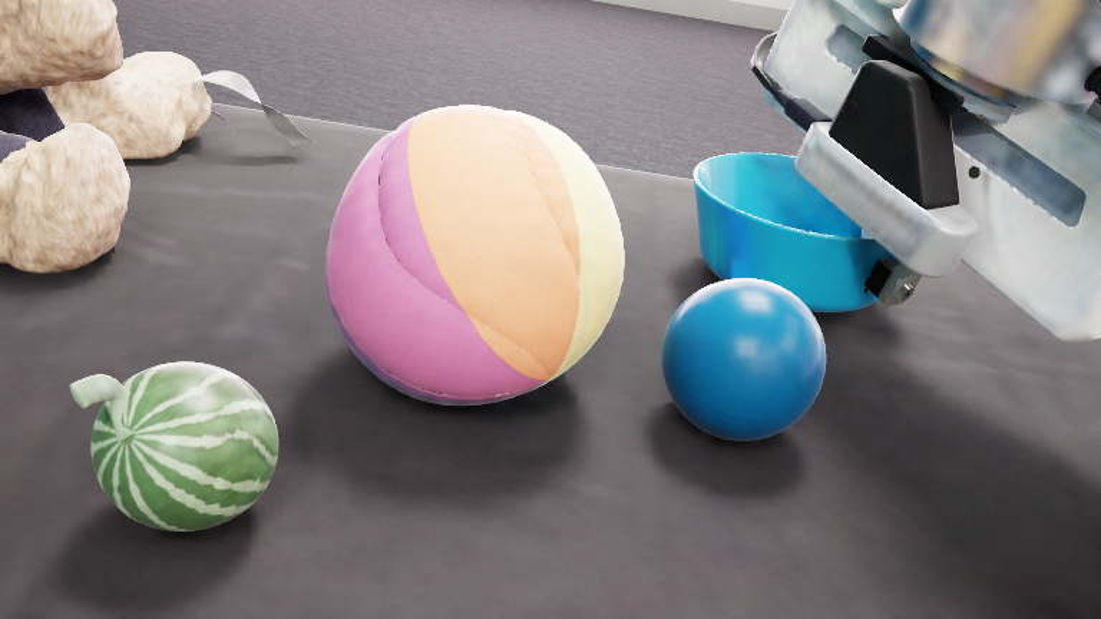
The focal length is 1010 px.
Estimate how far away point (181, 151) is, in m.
0.583
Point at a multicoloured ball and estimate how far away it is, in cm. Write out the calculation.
Location: (509, 247)
Opposite edges: (325, 255), (624, 255)
Span in the image = 624 - 325 = 299 px
Physical span ≈ 10.5 cm
Distance = focal length × physical span / span in the image = 1010 × 10.5 / 299 = 35.5 cm
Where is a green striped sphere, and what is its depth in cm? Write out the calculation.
Location: (192, 442)
Opposite edges: (92, 461), (277, 431)
Span in the image = √((277 - 92)² + (461 - 431)²) = 187 px
Physical span ≈ 5.0 cm
Distance = focal length × physical span / span in the image = 1010 × 5.0 / 187 = 27.0 cm
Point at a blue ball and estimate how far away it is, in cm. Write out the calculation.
Location: (757, 357)
Opposite edges: (661, 359), (825, 359)
Span in the image = 825 - 661 = 164 px
Physical span ≈ 6.0 cm
Distance = focal length × physical span / span in the image = 1010 × 6.0 / 164 = 37.0 cm
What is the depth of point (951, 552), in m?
0.352
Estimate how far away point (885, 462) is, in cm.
39.8
